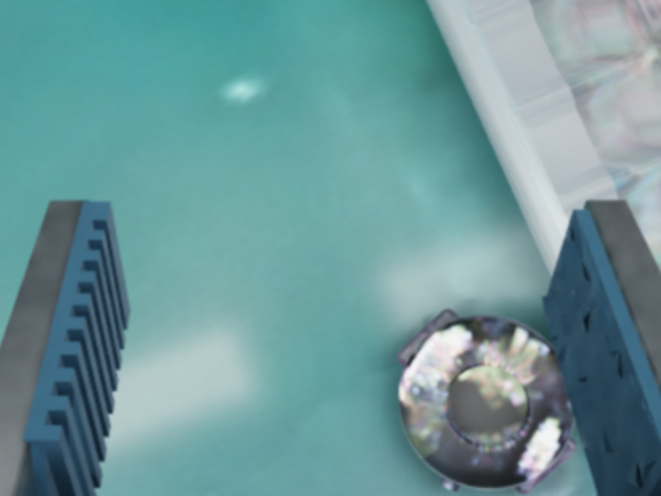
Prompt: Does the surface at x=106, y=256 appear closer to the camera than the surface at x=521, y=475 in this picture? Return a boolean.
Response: true

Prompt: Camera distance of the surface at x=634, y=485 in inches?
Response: 4.2 in

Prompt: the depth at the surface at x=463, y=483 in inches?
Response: 8.9 in

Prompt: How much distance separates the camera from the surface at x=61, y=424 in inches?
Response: 3.9 in

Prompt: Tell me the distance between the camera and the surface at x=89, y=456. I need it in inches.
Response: 4.4 in

